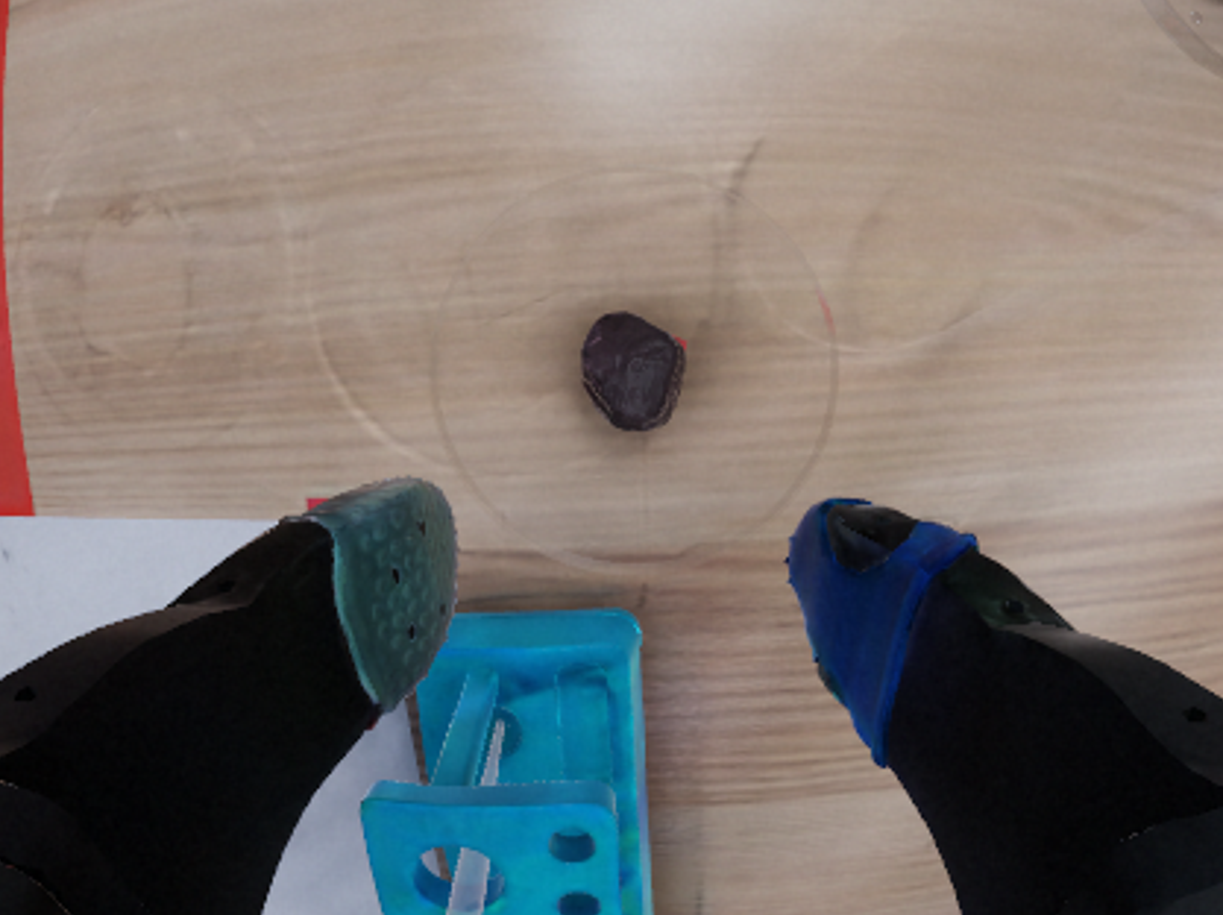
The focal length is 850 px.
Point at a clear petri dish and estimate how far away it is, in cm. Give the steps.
Pixel: (725, 271)
Edges: (428, 369), (838, 369)
Size in the image = 838 - 428 = 410 px
Physical size: about 10.0 cm
Depth = focal length * physical size / size in the image = 850 * 10.0 / 410 = 20.7 cm
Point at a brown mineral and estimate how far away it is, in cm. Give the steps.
Pixel: (617, 385)
Edges: (633, 314), (633, 431)
Size in the image = 431 - 314 = 117 px
Physical size: about 2.6 cm
Depth = focal length * physical size / size in the image = 850 * 2.6 / 117 = 18.9 cm
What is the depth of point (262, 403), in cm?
20.8
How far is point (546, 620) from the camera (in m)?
0.209
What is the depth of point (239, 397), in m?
0.207
